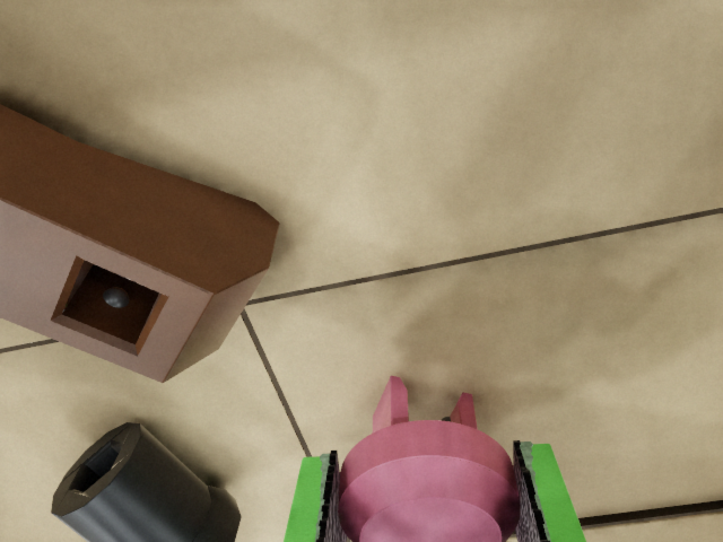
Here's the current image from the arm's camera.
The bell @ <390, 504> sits 5.3 inches from the camera.
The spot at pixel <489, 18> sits 4.5 inches from the camera.
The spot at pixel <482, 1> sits 4.4 inches from the camera.
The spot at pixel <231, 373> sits 6.7 inches from the camera.
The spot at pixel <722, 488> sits 7.5 inches from the camera.
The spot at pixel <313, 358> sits 6.5 inches from the camera.
